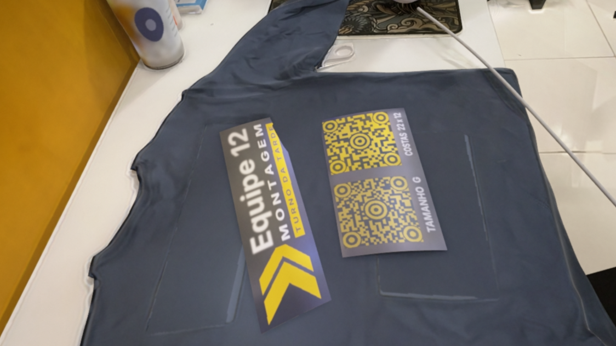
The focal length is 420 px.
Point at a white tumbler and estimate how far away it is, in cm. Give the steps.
Location: (141, 6)
Edges: (125, 31), (170, 6)
Span in pixels = sqrt((170 - 125)**2 + (31 - 6)**2) = 51 px
Physical span ~ 8.4 cm
Distance = focal length * physical span / span in pixels = 420 * 8.4 / 51 = 69.2 cm
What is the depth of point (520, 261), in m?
0.46
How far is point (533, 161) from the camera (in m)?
0.54
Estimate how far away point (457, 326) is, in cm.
42.5
